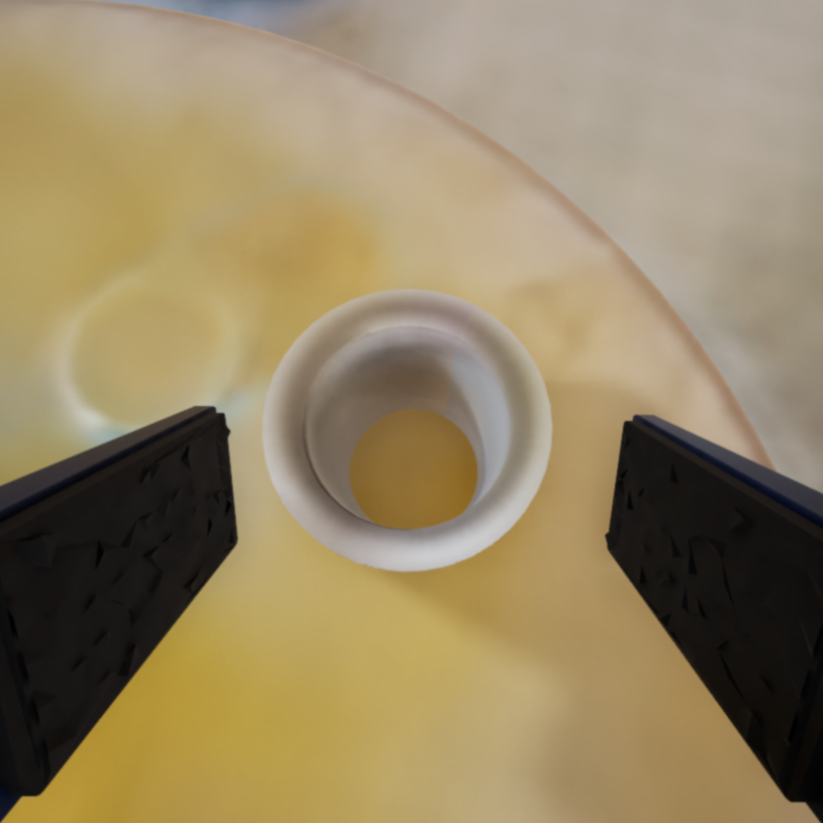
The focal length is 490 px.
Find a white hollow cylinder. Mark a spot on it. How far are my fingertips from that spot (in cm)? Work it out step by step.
Where the fingertips would meet: pixel (424, 483), depth ≈ 9.0 cm
White hollow cylinder: pixel (506, 387), depth ≈ 7.3 cm
Ahead = object depth − fingertip depth = 7.3 − 9.0 = -1.7 cm
Right of the fingertips ≈ 1.2 cm
Down from the fingertips ≈ -1.5 cm
Total distance = √(ahead² + right² + down²) = √((-1.7)² + 1.2² + (-1.5)²) = 2.6 cm
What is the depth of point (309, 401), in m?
0.074
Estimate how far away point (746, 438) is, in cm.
12.2
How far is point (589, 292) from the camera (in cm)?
12.8
